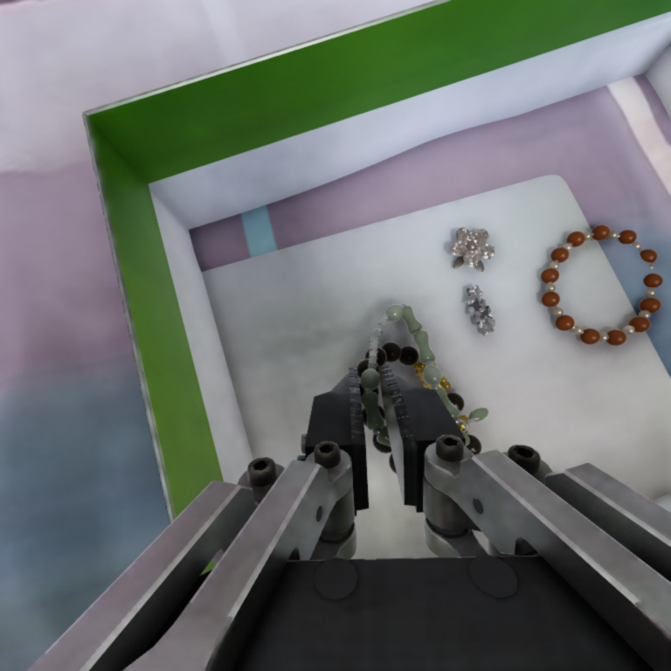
> At what distance from the camera does the small silver ornament near x=480, y=319 appear, in cm?
15.8 cm
> Is the distance from the camera to point x=173, y=336 greater than the distance to the silver flower charm near x=473, y=244?
no
> Compute the depth of the green bead bracelet near x=403, y=311 in camera coordinates. In cm, please.
14.6 cm
> Which sits closer to the camera, point x=169, y=19 or point x=459, y=232, in this frame?
point x=459, y=232
> The brown bead bracelet near x=556, y=257: less than 40 cm from camera?
yes
> How far away does point x=486, y=608 sit from the point where this was shot, in cm?
4.0 cm
> is the camera less than 10 cm away from point x=385, y=285
no
